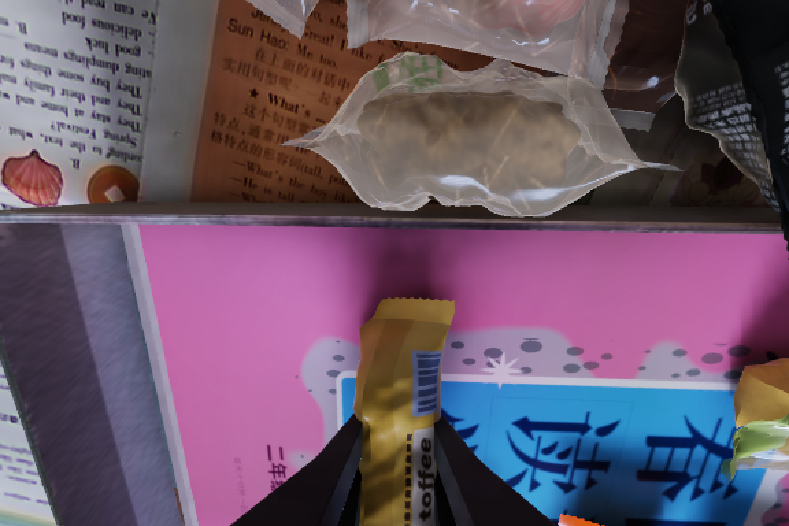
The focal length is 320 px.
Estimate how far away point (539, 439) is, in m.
0.121
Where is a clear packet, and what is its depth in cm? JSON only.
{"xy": [400, 134], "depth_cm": 6.3}
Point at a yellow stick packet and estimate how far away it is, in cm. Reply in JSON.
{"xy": [399, 495], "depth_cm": 9.0}
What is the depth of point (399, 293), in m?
0.108
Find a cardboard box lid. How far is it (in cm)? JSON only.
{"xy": [73, 293], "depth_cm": 9.7}
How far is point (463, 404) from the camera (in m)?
0.119
